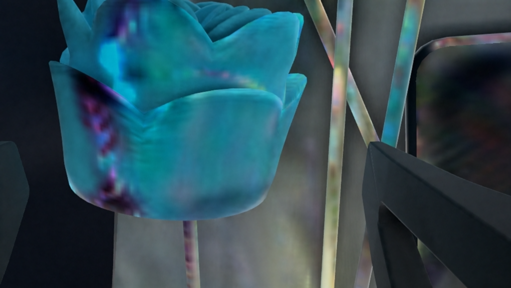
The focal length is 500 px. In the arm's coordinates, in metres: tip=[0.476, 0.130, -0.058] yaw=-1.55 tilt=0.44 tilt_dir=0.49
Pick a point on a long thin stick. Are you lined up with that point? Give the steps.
Long thin stick: pixel (347, 19)
Spot straight below the gripper: (238, 136)
Gap right in the picture ~ 0.032 m
Gap up in the picture ~ 0.034 m
Picture right, in the arm's axes = (cos(yaw), sin(yaw)) = (cos(-1.55), sin(-1.55)) = (0.021, -1.000)
Picture up, in the arm's axes = (-sin(yaw), cos(yaw)) = (1.000, 0.021)
Move = gap right * picture right + gap up * picture up = 0.032 * (0.021, -1.000) + 0.034 * (1.000, 0.021) = (0.035, -0.031) m
Goal = tip + move = (0.476, 0.130) + (0.035, -0.031) = (0.511, 0.099) m
Length of the move = sqrt(0.035**2 + (-0.031)**2) = 0.047 m
Lined up (within 0.02 m)? 0.047 >= 0.02, so no
